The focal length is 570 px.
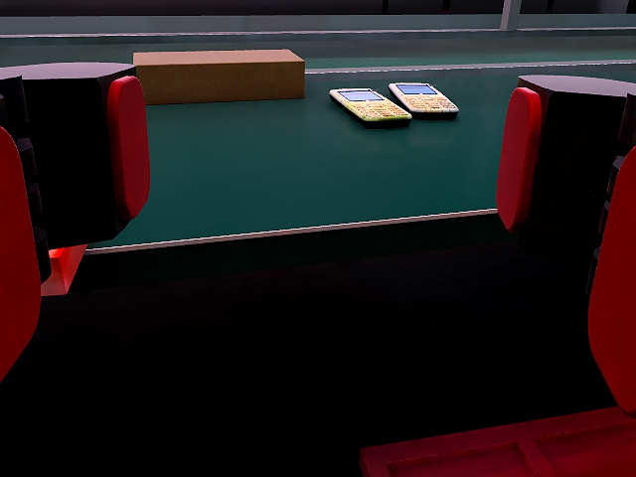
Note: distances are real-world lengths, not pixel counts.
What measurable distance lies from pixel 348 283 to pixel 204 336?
49.4cm

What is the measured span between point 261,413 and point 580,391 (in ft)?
2.510

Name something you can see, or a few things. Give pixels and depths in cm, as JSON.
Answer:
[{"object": "gold phone", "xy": [361, 107], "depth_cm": 60.0}]

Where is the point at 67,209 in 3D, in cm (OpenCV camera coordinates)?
(-5.7, -0.7, 12.9)

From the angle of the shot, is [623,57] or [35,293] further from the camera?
[623,57]

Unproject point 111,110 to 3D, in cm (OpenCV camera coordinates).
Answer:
(-4.7, -2.9, 12.9)

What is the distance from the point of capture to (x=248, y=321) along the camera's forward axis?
1.595 meters

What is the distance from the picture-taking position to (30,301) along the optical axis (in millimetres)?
90

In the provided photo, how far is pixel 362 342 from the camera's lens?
4.989 feet

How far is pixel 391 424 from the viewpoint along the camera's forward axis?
1.256 m

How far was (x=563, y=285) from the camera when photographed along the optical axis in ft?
5.927

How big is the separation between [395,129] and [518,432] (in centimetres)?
34.9

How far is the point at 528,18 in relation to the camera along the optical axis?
1.671 m

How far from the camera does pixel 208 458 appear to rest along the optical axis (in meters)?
1.162

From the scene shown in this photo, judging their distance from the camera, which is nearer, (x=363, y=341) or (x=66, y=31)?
(x=66, y=31)

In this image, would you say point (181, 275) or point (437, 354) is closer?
point (181, 275)

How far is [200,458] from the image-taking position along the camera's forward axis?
1161 millimetres

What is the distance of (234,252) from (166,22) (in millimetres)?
1196
